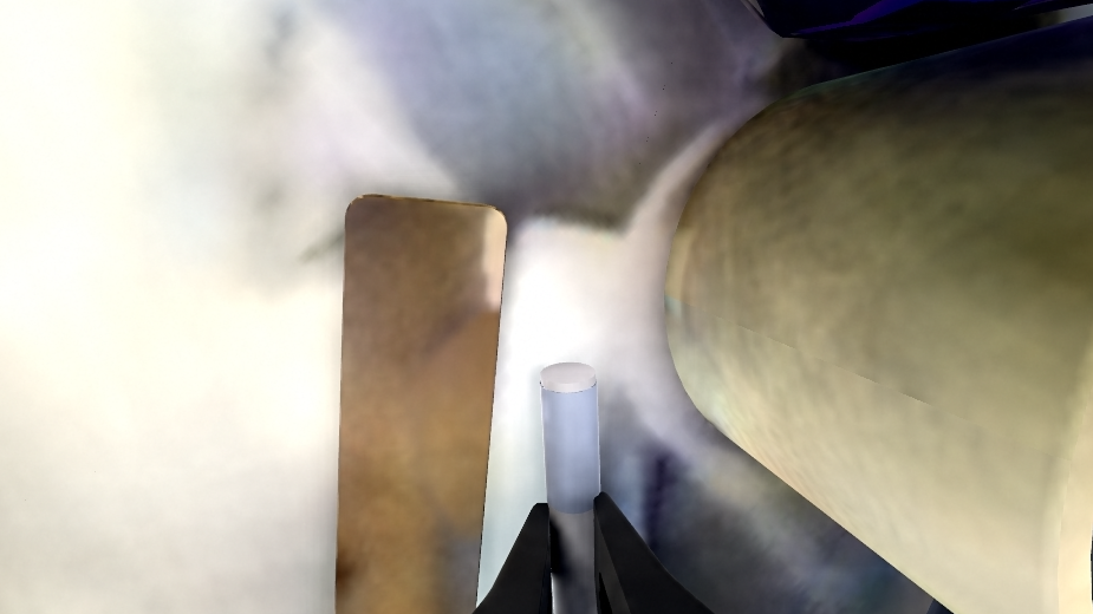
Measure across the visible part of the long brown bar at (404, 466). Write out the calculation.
Actual size ≈ 2.7 cm
Endpoints: (338, 465), (487, 469)
Size in the image = √((487 − 338)² + (469 − 465)²) = 149 px
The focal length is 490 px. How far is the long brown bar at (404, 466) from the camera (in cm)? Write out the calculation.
Depth = focal length × actual size ÷ size in the image = 490 × 2.7 ÷ 149 = 8.9 cm
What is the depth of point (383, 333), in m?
0.084
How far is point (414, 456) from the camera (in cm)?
9.0
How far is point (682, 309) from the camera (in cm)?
9.8
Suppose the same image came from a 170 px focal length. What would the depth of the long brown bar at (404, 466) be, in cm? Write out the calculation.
Depth = focal length × actual size ÷ size in the image = 170 × 2.7 ÷ 149 = 3.1 cm
